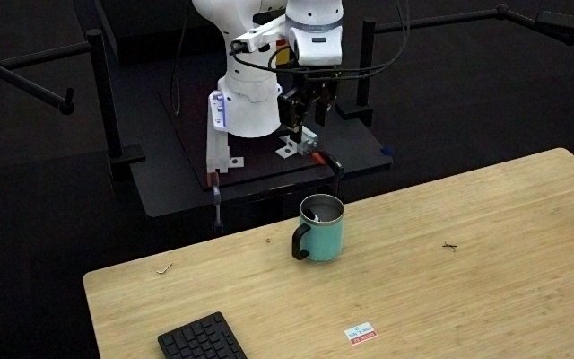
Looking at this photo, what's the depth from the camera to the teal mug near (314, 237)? Around 1.33 metres
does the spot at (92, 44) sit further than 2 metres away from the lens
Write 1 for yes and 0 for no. 0
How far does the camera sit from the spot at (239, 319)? Around 1.26 metres
